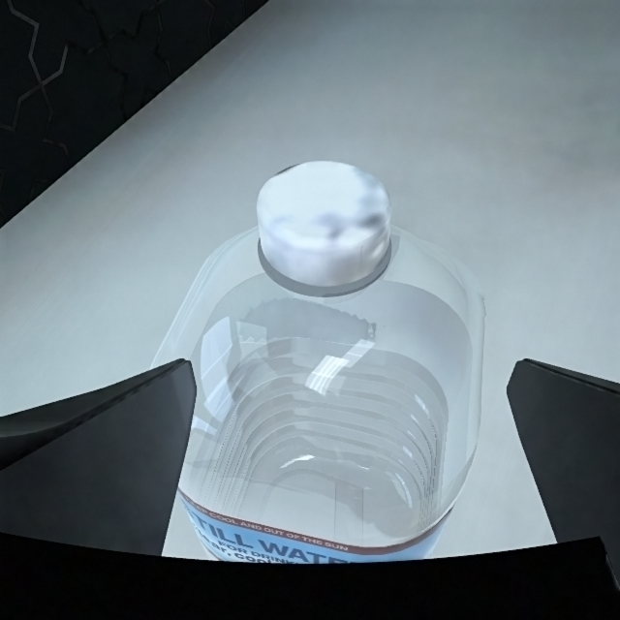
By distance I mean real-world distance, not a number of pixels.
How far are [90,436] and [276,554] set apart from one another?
0.186 m

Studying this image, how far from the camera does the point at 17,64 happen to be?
23.20 inches

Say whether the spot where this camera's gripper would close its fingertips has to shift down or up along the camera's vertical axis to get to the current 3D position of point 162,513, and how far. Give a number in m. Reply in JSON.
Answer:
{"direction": "down", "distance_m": 0.024}

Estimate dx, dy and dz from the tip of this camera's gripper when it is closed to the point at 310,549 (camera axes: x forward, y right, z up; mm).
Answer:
(90, -10, -78)

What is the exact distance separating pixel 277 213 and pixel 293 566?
0.531ft

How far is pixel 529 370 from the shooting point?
0.126m

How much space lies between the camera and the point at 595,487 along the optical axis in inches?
3.92

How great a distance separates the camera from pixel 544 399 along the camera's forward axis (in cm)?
11.8

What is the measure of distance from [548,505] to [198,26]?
878 mm

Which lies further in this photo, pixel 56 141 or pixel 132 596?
pixel 56 141

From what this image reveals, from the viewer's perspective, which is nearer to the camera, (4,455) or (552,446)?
(4,455)

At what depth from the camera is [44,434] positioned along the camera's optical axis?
0.067 metres

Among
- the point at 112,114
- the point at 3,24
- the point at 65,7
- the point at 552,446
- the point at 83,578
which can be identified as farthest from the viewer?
the point at 112,114

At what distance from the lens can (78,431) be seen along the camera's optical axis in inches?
2.90

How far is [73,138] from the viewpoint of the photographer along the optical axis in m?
0.689

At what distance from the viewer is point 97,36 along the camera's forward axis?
0.674 m

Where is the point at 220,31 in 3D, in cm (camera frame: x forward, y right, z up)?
(90.0, -13.7, 42.7)

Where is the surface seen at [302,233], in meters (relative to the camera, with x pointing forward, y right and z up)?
(0.169, -0.002, 0.022)

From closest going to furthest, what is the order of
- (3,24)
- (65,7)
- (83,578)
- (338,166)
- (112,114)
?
(83,578)
(338,166)
(3,24)
(65,7)
(112,114)

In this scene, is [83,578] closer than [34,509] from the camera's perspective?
Yes

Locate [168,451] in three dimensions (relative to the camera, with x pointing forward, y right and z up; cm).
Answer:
(11.5, -2.8, -2.8)

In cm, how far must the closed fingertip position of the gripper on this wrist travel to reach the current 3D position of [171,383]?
4.3

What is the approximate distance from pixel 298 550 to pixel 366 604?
0.752 feet

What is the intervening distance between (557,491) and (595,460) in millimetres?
18

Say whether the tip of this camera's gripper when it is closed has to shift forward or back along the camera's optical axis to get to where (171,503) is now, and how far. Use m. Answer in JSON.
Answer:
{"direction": "back", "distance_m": 0.018}

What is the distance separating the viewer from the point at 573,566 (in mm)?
17
